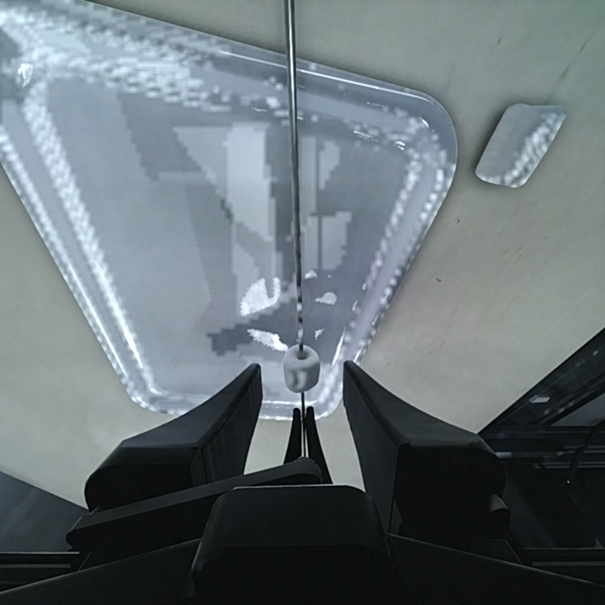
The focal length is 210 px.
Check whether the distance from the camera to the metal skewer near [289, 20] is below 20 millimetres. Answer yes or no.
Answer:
No.
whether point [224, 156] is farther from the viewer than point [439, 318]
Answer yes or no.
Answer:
No.
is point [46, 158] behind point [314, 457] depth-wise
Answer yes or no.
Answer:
No.
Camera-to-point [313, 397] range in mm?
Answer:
222
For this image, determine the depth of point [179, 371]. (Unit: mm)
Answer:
188
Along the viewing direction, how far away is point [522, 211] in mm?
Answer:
120
